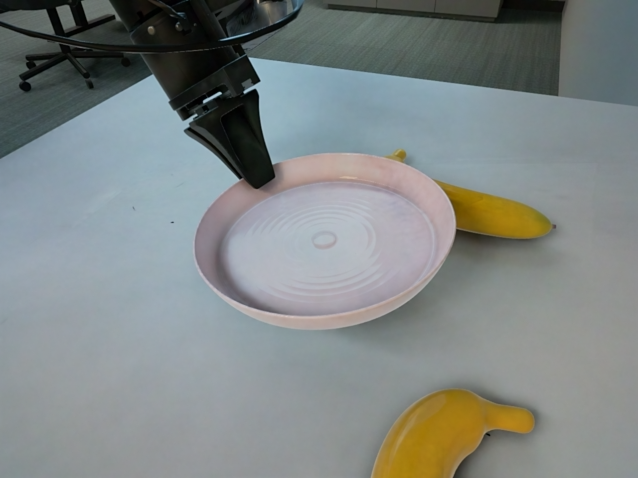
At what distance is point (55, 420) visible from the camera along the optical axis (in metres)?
0.291

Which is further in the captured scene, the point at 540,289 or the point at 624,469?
the point at 540,289

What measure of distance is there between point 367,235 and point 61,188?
354 millimetres

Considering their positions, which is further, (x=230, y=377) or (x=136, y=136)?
(x=136, y=136)

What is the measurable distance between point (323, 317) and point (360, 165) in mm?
175

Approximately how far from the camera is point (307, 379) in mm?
310

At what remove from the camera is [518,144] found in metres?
0.547

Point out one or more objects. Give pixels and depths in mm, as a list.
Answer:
- pink plate (336, 210): 364 mm
- yellow banana (437, 450): 236 mm

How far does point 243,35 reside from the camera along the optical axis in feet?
0.819

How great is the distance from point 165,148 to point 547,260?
17.09 inches

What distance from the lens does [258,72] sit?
29.30 inches

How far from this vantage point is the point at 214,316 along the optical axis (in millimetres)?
353

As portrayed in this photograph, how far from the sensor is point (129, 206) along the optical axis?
46.7cm

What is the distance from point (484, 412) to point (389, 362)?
0.241ft

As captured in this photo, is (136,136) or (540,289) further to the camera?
(136,136)

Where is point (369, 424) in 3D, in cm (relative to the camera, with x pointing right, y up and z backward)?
(3.1, -11.5, -28.5)

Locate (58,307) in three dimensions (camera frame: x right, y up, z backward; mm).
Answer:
(-206, -54, -364)

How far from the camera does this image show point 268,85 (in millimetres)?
700
